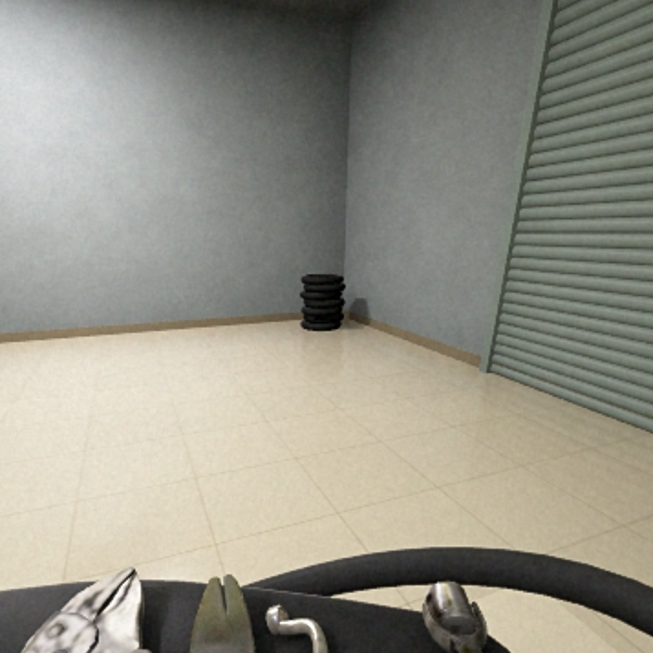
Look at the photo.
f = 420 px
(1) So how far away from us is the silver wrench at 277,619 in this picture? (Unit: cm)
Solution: 18.6cm
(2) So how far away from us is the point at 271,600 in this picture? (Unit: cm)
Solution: 21.4cm
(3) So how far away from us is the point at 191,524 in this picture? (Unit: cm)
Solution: 144.4cm
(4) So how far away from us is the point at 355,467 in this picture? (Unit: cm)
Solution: 191.0cm
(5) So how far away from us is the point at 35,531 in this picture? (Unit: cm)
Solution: 137.5cm
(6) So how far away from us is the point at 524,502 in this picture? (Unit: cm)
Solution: 164.8cm
